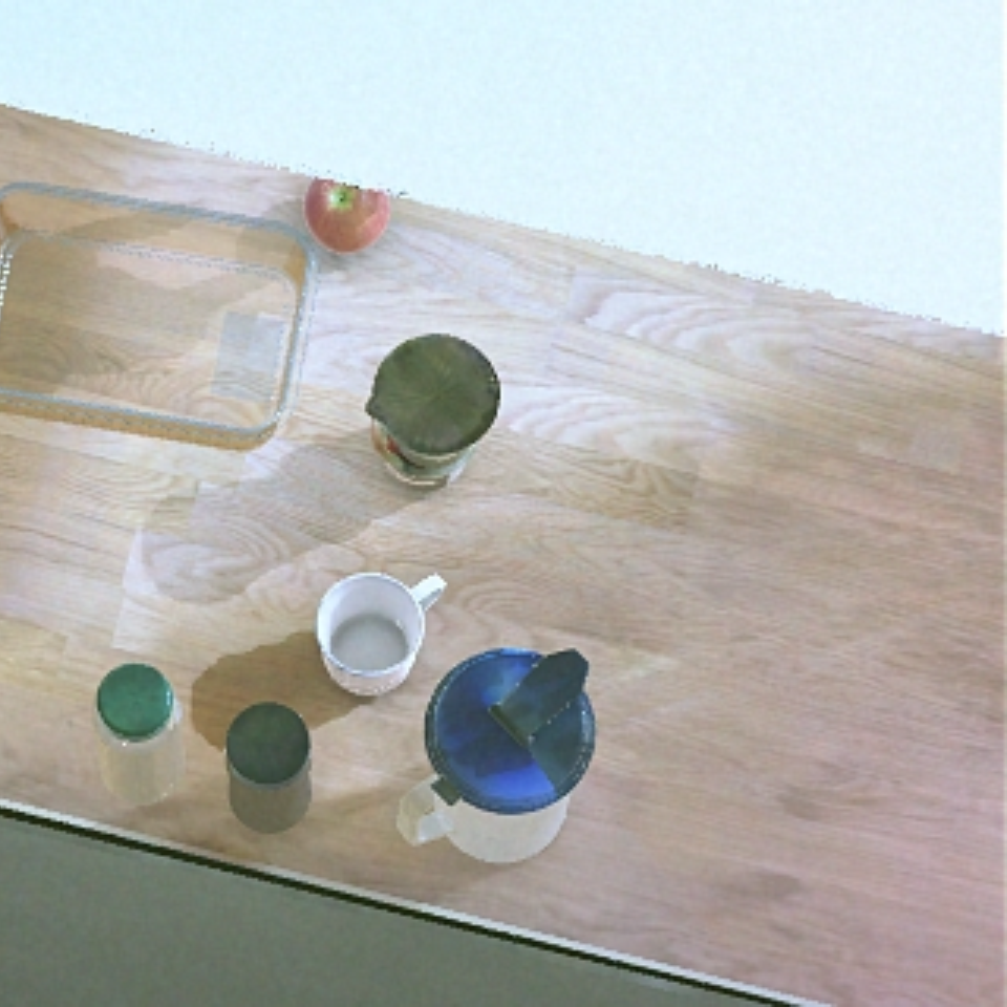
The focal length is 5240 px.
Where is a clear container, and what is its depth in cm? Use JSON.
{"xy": [124, 363], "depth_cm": 422.4}
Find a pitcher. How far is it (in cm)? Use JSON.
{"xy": [464, 829], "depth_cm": 402.5}
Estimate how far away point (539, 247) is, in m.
4.252
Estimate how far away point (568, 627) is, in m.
4.152
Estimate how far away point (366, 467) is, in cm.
419.7
